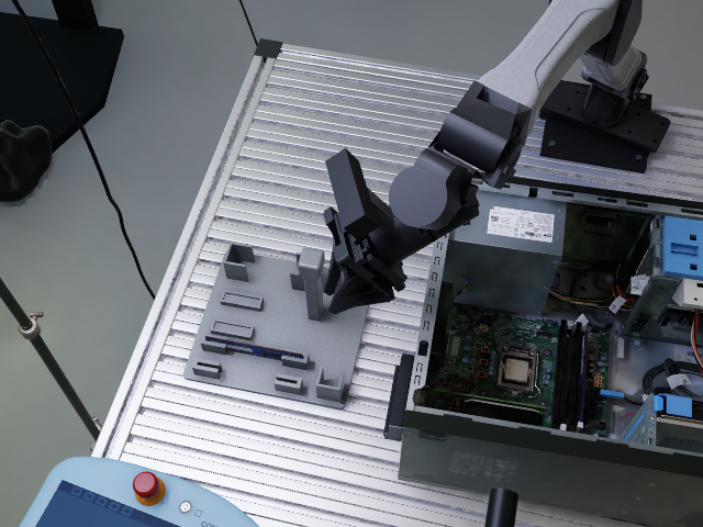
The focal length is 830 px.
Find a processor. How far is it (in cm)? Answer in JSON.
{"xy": [516, 370], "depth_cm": 108.6}
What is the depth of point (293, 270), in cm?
119.1
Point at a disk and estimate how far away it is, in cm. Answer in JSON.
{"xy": [662, 411], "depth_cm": 91.3}
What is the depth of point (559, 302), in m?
1.155
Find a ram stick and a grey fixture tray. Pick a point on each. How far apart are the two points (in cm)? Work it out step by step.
Ram stick: pixel (245, 349), depth ≈ 111.1 cm
Grey fixture tray: pixel (267, 314), depth ≈ 115.6 cm
Gap in the image plane ≈ 5.3 cm
Depth gap = 115.6 − 111.1 = 4.5 cm
Straight-line distance = √(gap in the image plane² + depth gap²) = √(5.3² + 4.5²) = 7.0 cm
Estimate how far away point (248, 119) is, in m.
1.345
